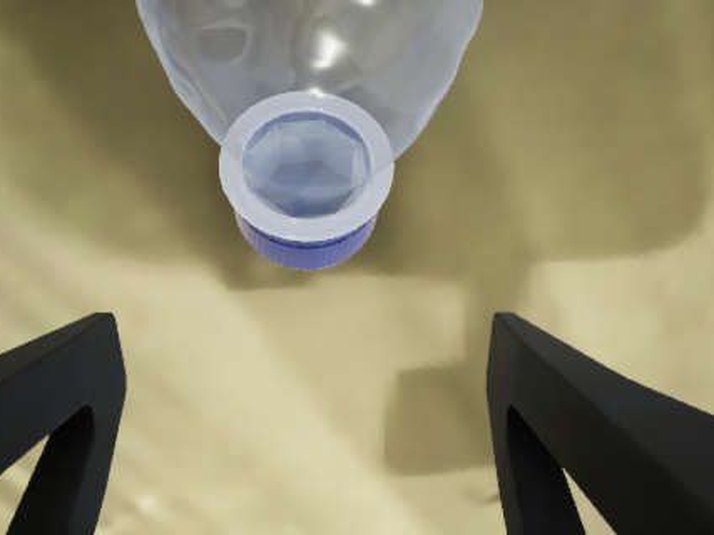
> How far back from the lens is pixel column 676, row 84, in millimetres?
167 millimetres
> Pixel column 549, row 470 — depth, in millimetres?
99 millimetres
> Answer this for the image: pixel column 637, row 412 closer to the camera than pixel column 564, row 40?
yes
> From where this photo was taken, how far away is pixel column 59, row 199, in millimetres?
159 millimetres
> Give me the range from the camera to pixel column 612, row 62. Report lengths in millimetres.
161 millimetres
